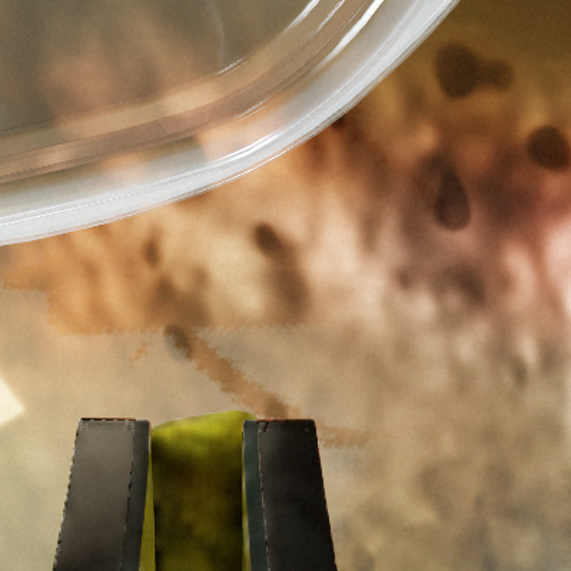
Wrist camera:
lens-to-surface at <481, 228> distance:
8 in
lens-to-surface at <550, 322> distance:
8 in
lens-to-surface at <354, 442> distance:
8 in
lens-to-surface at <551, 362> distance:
8 in
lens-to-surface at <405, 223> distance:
8 in
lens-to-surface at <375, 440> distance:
9 in
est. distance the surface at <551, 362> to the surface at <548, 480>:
1 in
